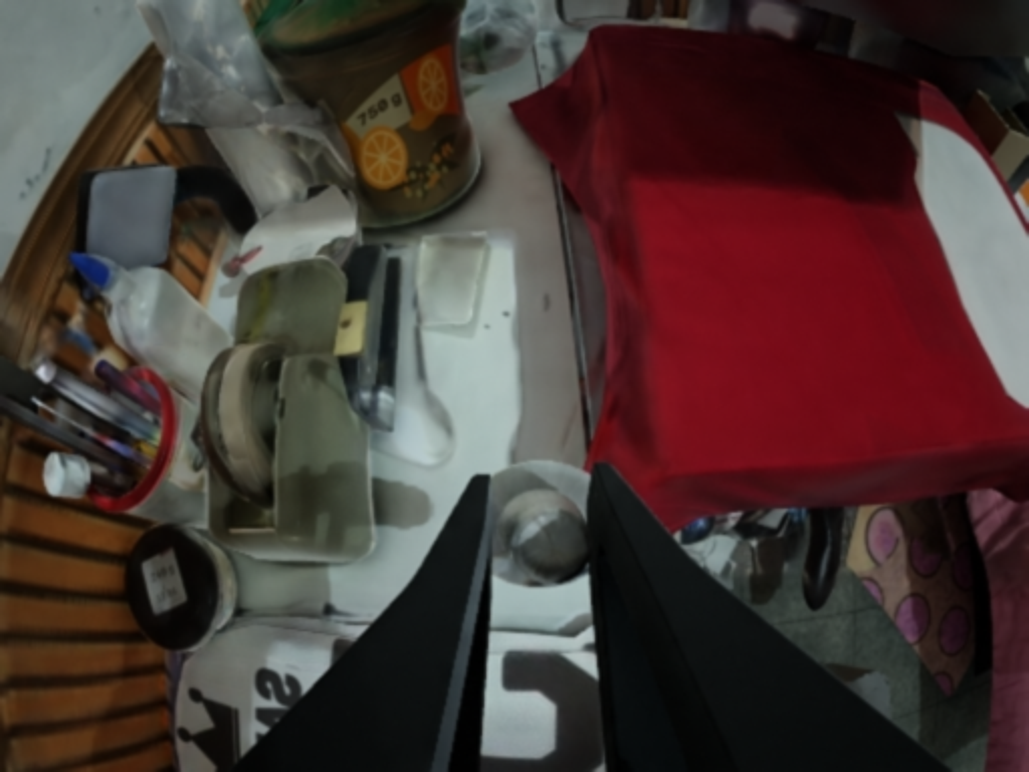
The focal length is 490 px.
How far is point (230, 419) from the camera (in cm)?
20.9
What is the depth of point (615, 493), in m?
0.07
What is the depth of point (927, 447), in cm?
19.6
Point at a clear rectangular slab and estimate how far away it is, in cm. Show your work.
Location: (451, 278)
Edge pixels: (418, 276), (478, 279)
Size in the image = √((478 − 418)² + (279 − 276)²) = 60 px
Real size ≈ 4.7 cm
Depth = focal length × real size / size in the image = 490 × 4.7 / 60 = 38.4 cm
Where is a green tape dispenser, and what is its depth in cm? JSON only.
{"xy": [266, 477], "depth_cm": 22.2}
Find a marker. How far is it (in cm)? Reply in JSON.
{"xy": [71, 469], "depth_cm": 16.8}
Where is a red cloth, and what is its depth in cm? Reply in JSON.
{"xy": [780, 210], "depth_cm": 25.2}
